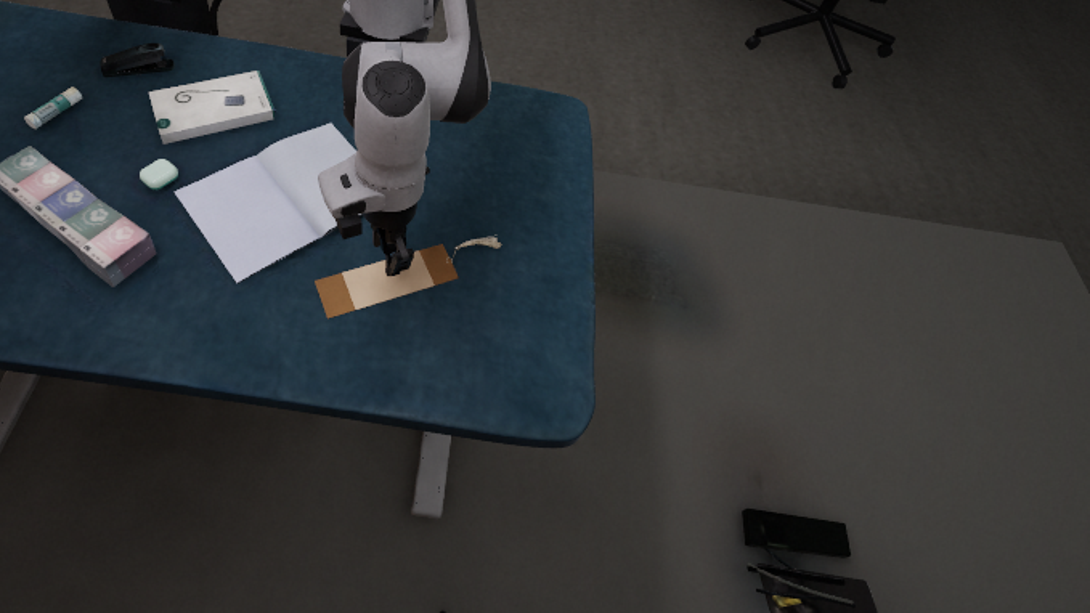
which is nearer, the open white notebook or the black box @ x=777, y=527
1: the open white notebook
2: the black box
Answer: 1
If I'm looking through this camera, how far away is the black stapler?
1: 1.187 m
2: 0.177 m
3: 0.630 m
4: 0.334 m
Answer: 1
Checking: how far is the white box @ x=199, y=116 from my camera right now?
1: 1.143 m
2: 0.652 m
Answer: 1
